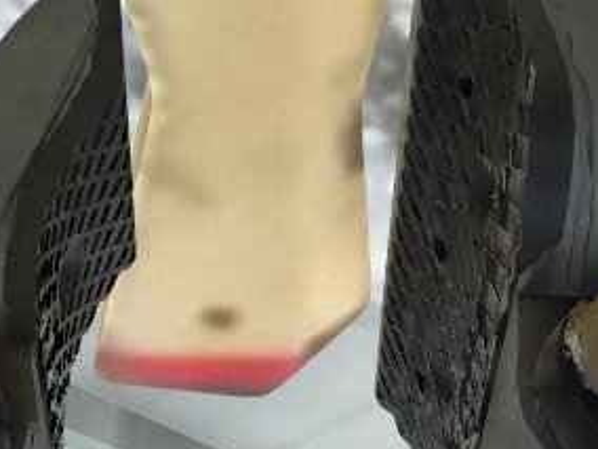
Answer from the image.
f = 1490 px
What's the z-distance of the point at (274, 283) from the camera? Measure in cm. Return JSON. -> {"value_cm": 14.4}
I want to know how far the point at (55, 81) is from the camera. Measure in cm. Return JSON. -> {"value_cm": 10.8}
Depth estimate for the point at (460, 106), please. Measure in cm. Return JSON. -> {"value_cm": 10.3}
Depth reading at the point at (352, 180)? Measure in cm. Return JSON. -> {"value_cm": 13.2}
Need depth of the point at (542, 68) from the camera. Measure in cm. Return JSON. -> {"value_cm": 8.6}
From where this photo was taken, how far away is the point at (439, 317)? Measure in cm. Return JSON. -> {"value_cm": 11.9}
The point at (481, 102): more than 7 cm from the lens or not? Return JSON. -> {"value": true}
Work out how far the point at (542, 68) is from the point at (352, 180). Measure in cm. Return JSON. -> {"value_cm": 4.8}
